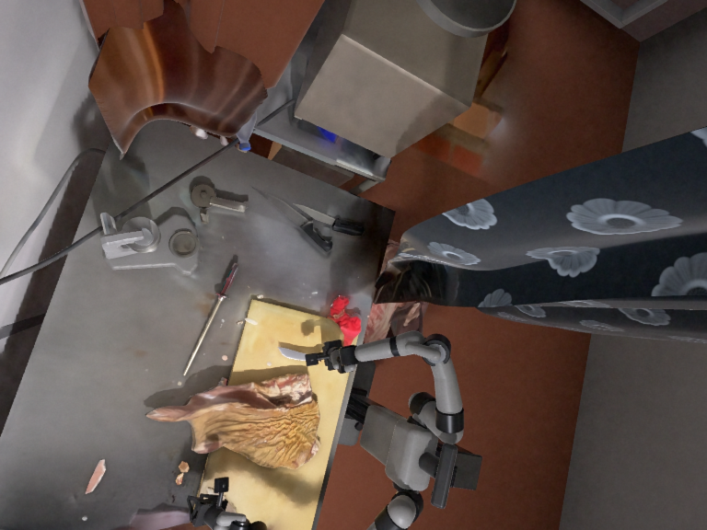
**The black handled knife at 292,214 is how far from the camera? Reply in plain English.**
1.70m or so.

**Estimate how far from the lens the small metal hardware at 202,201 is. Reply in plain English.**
Maybe 1.55m.

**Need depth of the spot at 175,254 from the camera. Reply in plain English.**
The camera is 1.50m from the spot at 175,254.

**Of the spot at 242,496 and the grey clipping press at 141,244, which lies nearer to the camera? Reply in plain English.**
The closer one is the grey clipping press at 141,244.

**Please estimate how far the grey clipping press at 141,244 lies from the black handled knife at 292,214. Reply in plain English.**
About 0.63m, straight-line.

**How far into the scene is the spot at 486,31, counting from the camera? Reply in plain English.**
Somewhere near 1.02m.

